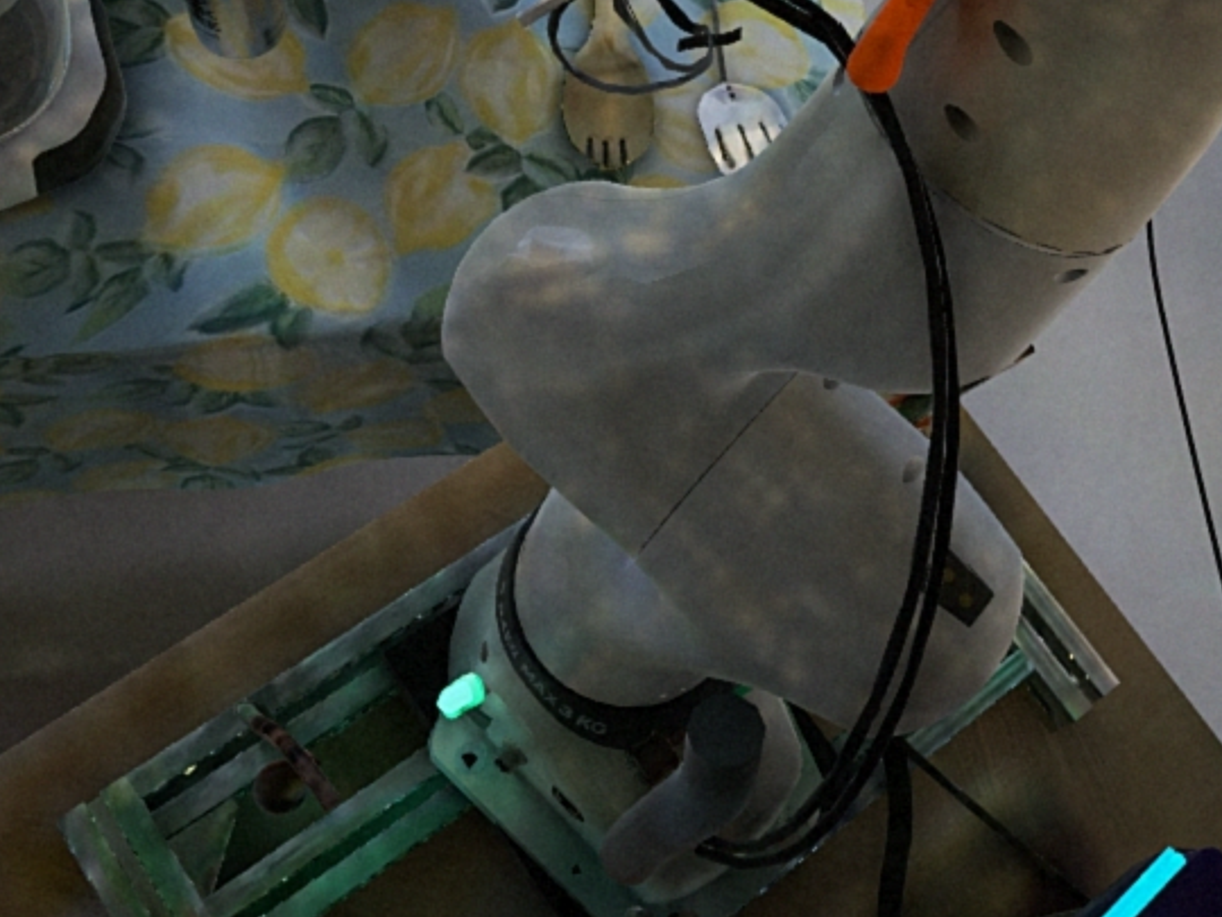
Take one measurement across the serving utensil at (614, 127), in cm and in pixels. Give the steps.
Actual size ≈ 6.3 cm
Edge pixels: (561, 113), (651, 138)
Size in the image = √((651 - 561)² + (138 - 113)²) = 93 px
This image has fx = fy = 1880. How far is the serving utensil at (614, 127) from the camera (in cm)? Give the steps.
Depth = focal length · actual size / size in the image = 1880 · 6.3 / 93 = 127.4 cm
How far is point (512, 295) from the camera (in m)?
0.689
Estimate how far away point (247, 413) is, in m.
1.260
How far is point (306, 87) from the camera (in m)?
1.249
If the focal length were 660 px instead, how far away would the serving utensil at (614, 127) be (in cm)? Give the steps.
Depth = focal length · actual size / size in the image = 660 · 6.3 / 93 = 44.7 cm
